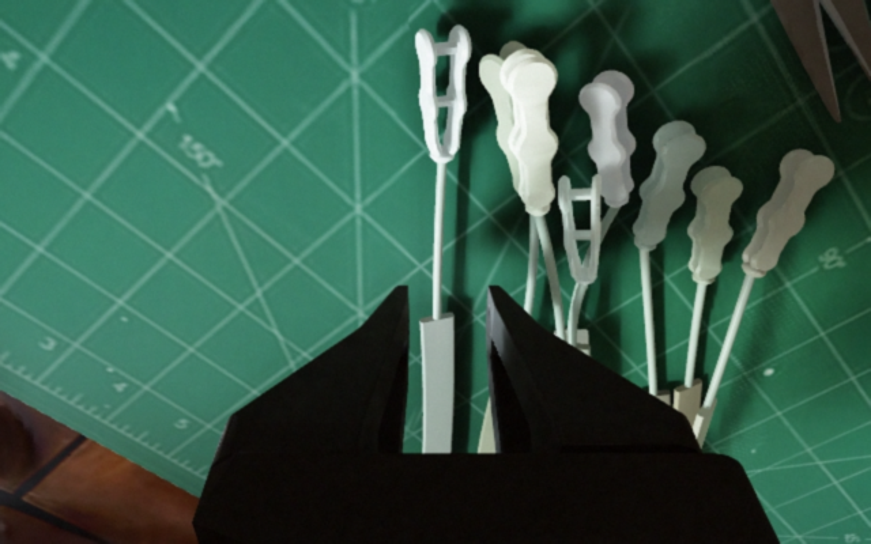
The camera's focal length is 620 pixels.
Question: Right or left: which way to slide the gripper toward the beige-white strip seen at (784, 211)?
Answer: Right

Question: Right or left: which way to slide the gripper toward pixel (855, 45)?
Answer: Right

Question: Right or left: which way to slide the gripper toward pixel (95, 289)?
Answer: Left

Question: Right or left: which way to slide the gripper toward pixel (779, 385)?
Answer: Right

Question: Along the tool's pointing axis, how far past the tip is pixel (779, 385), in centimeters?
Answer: 2cm

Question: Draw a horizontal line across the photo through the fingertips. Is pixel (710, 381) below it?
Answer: Yes

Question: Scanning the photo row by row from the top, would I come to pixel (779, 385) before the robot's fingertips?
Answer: No

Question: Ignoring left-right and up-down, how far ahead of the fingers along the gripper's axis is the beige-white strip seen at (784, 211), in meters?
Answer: 0.01m

